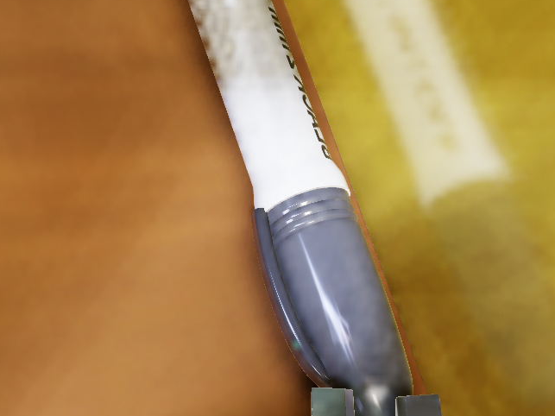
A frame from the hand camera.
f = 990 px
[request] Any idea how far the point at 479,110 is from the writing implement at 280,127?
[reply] 38 mm
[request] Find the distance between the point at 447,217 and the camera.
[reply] 188 mm
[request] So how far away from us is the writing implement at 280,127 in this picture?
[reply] 190 mm
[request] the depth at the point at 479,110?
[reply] 178 mm
